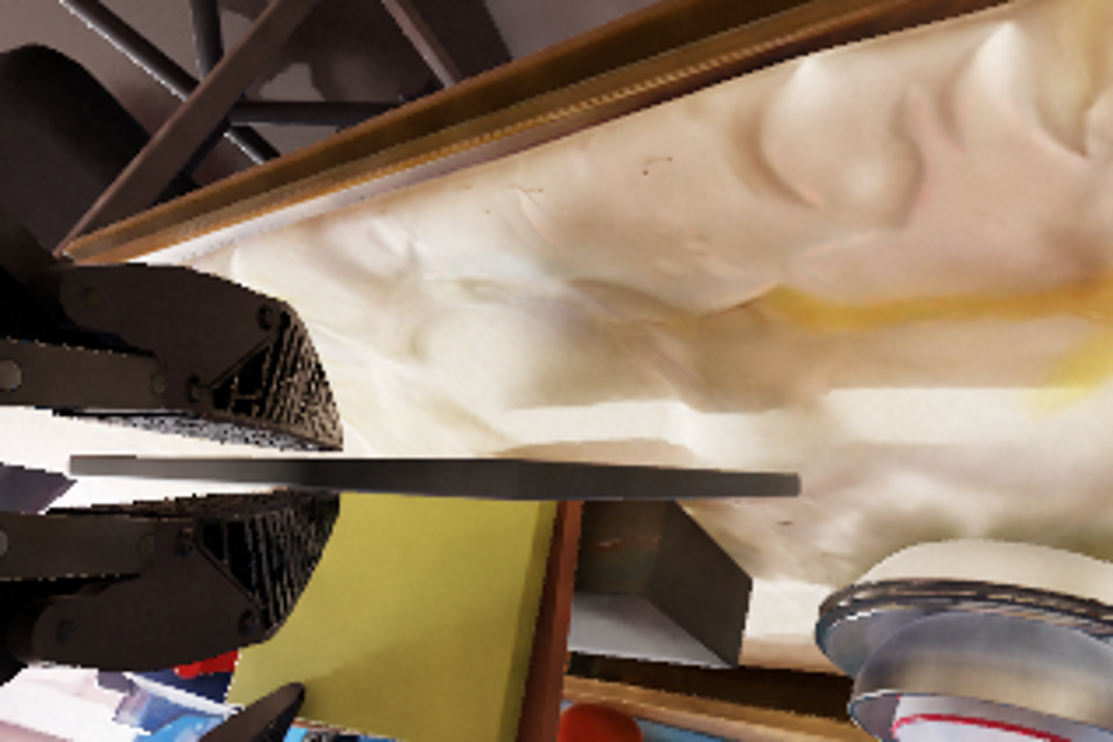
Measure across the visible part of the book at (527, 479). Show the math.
True span: about 23.1 cm
Opposite edges: (67, 473), (801, 483)
Span in pixels = sqrt((801 - 67)^2 + (483 - 473)^2) = 734 px
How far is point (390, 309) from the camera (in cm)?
28.1
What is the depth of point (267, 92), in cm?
120.2
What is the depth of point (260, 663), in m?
0.413
